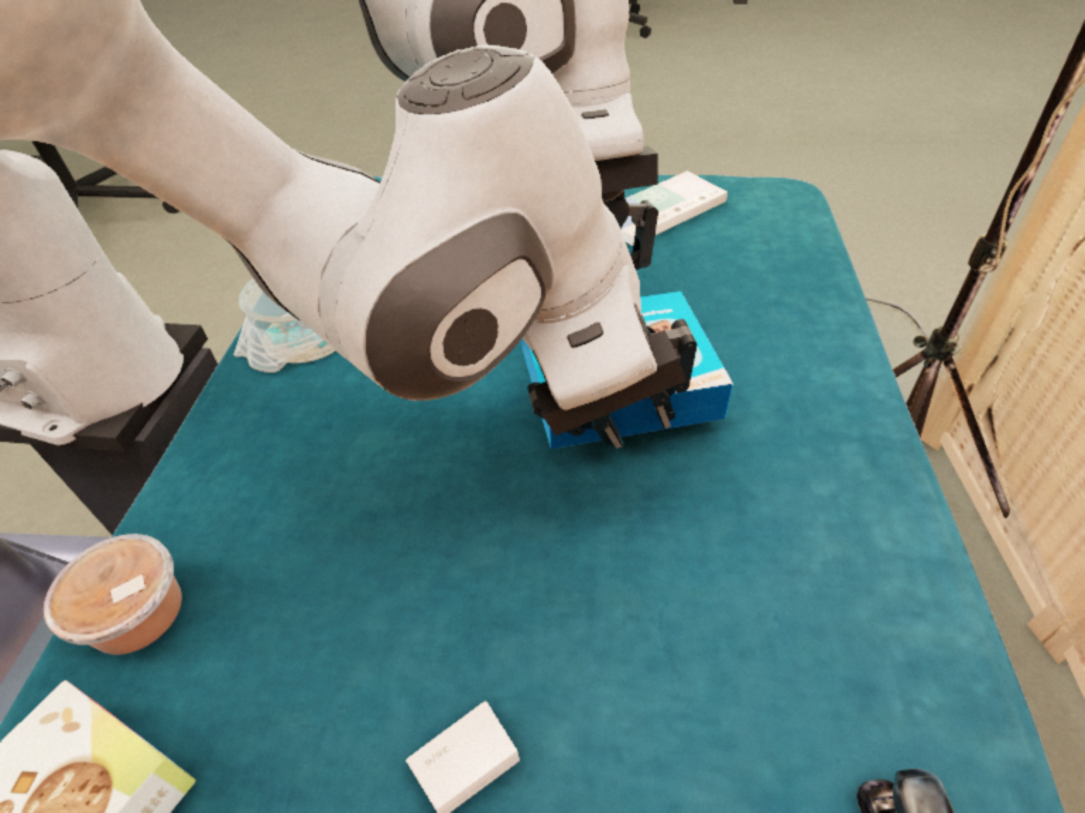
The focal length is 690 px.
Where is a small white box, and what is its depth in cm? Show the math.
Location: (458, 771)
Edge pixels: (443, 731), (484, 787)
Size in pixels = √((484 − 443)² + (787 − 731)²) = 69 px
Actual size ≈ 4.3 cm
Distance from the camera = focal length × actual size ÷ size in pixels = 690 × 4.3 ÷ 69 = 43.0 cm
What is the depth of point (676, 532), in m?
0.572
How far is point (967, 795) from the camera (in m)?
0.428
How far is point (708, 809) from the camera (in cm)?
43.0
